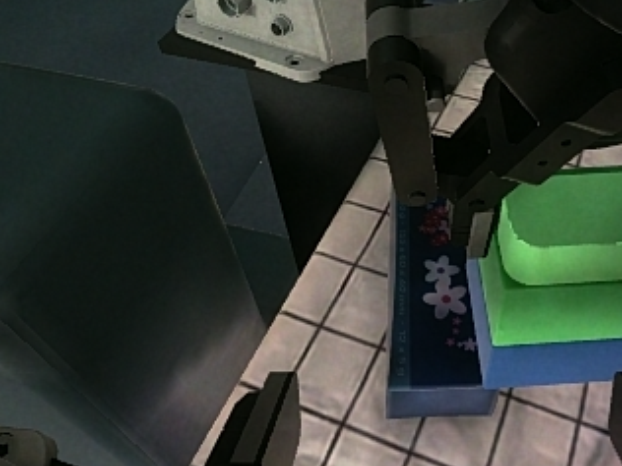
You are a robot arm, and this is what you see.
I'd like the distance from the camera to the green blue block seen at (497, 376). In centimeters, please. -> 21.6 centimeters
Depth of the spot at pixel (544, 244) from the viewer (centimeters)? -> 15.2 centimeters
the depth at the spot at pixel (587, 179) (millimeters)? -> 164 millimeters
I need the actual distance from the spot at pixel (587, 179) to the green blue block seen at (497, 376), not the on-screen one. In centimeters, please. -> 9.1 centimeters
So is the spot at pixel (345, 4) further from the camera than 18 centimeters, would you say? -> Yes
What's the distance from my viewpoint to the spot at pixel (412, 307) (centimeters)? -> 29.2 centimeters
